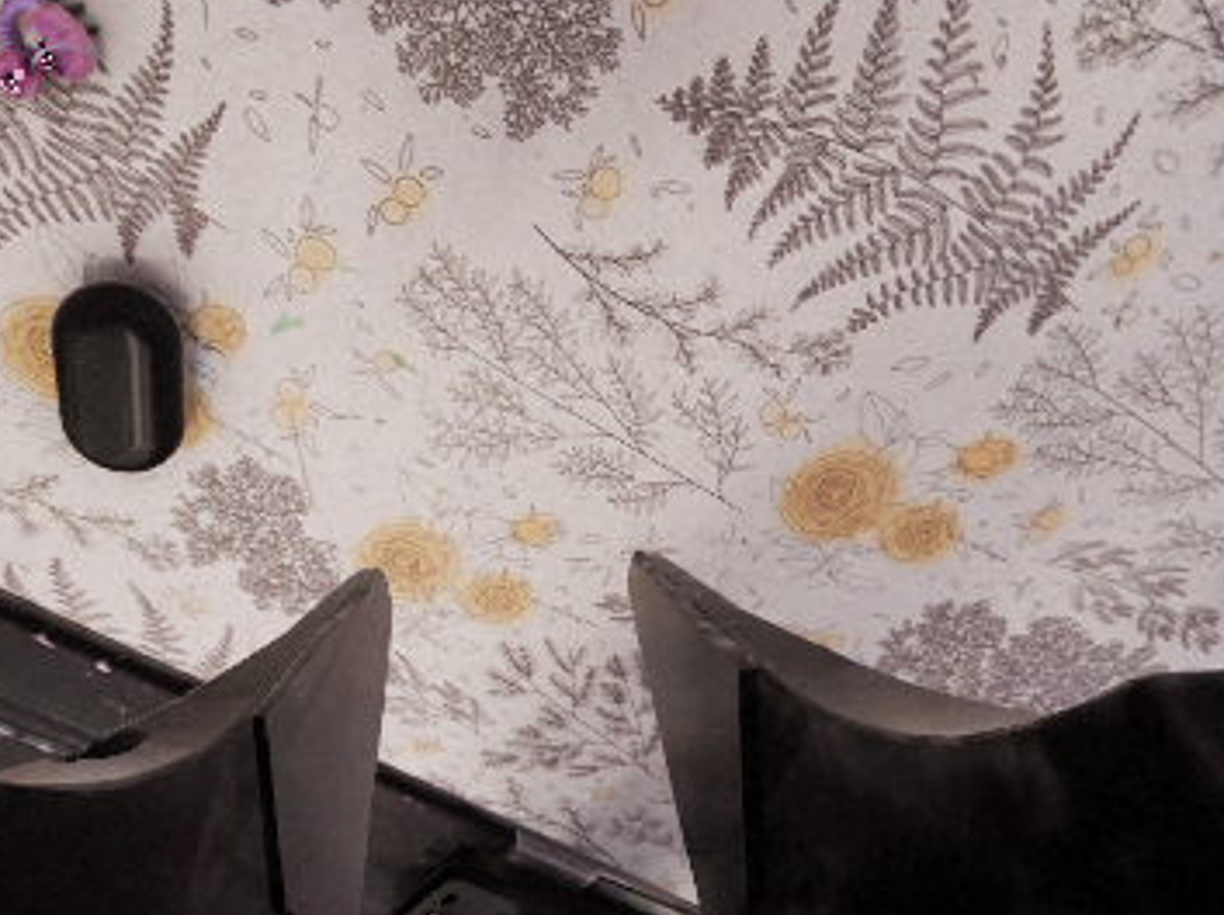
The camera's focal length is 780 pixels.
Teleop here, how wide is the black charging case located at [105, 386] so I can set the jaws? approximately 0.039 meters
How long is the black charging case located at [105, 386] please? approximately 0.066 meters
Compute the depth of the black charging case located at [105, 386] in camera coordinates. approximately 0.248 meters
